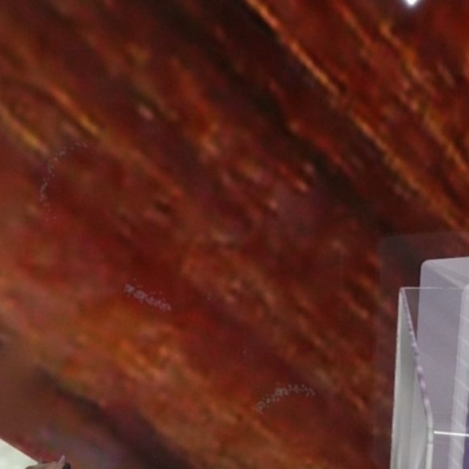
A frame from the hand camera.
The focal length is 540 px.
sideways offset point column 384, row 321 vs gripper
4.0cm to the right
In the left-right direction, how far is point column 37, row 426 from the fingers?
9.4cm to the left
Determine the left-right offset of point column 131, row 406 from the fingertips.
6.1cm to the left
Advance the TCP 9.7cm along its approach direction: would it remain short of point column 37, row 426? Answer yes or no.
no
